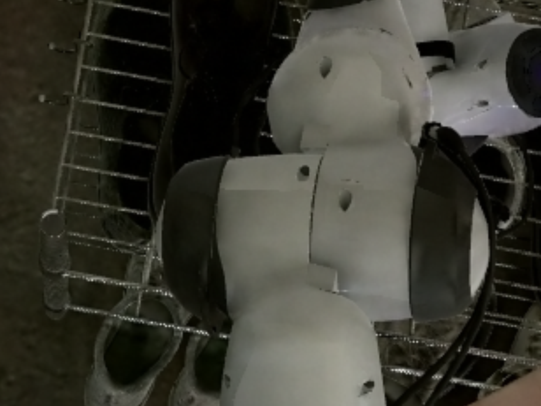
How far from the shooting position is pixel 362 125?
6.983ft

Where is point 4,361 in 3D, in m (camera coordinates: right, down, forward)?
(-0.283, 0.168, 3.415)

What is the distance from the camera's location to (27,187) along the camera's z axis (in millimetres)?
3437

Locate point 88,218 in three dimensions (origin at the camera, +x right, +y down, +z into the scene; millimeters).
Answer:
(-194, 17, 3438)

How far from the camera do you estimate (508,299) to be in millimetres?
3458

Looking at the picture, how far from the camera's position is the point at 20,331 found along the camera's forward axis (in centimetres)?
342.0

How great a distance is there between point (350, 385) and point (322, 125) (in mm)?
201

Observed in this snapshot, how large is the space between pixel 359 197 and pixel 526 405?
497mm

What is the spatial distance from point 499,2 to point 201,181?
1.315m

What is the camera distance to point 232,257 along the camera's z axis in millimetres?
2072

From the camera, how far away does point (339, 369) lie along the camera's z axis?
2.012 m

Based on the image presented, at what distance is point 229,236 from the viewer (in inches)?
81.67

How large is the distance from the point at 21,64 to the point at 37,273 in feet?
0.742

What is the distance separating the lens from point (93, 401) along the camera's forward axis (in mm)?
3363

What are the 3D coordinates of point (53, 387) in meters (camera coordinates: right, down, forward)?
(-0.231, 0.196, 3.415)

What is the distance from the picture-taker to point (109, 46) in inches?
128.20
